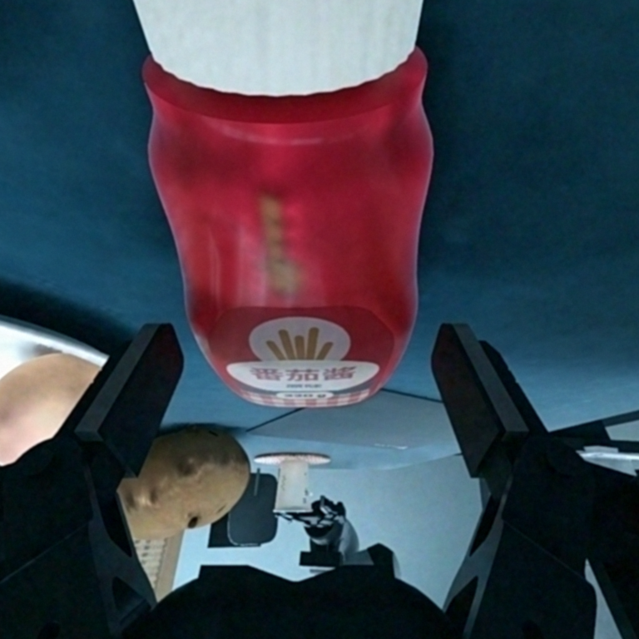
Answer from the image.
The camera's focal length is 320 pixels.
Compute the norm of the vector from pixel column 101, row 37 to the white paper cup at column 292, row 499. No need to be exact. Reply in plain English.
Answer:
The estimated distance from the white paper cup at column 292, row 499 to pixel column 101, row 37 is 68 centimetres.
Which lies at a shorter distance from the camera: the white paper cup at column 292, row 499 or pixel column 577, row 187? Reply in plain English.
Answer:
Of pixel column 577, row 187 and the white paper cup at column 292, row 499, the one nearer the lens is pixel column 577, row 187.
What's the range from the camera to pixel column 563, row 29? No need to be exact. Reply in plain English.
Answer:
In camera coordinates, pixel column 563, row 29 has a depth of 6 centimetres.
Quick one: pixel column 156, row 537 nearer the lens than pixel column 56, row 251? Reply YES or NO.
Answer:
NO.
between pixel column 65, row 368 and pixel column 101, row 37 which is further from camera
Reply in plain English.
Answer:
Out of pixel column 65, row 368 and pixel column 101, row 37, the one further from the camera is pixel column 65, row 368.
